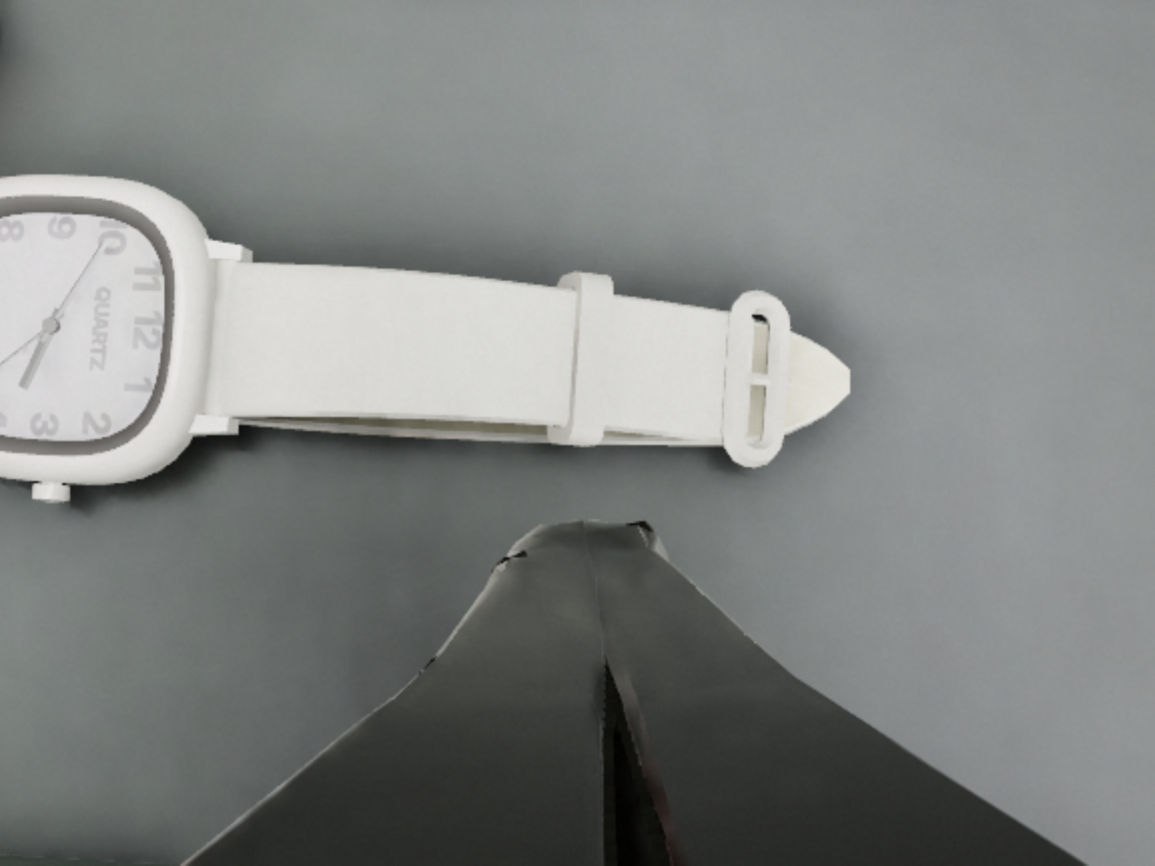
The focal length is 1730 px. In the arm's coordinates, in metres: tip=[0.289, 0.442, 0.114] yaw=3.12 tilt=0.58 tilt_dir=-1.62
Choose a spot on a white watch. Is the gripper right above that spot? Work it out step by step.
White watch: pixel (113, 351)
Spot straight below the gripper: (540, 580)
Offset right in the picture ≈ -0.047 m
Offset up in the picture ≈ 0.025 m
Picture right, in the arm's axes = (cos(yaw), sin(yaw)) = (cos(3.12), sin(3.12)) = (-1.000, 0.022)
Picture up, in the arm's axes = (-sin(yaw), cos(yaw)) = (-0.022, -1.000)
Move = offset right * picture right + offset up * picture up = -0.047 * (-1.000, 0.022) + 0.025 * (-0.022, -1.000) = (0.046, -0.026) m
Target = tip + move = (0.289, 0.442) + (0.046, -0.026) = (0.335, 0.416) m
Distance to move = sqrt(0.046^2 + (-0.026)^2) = 0.053 m
Lined up (within 0.02 m)? 0.053 >= 0.02, so no
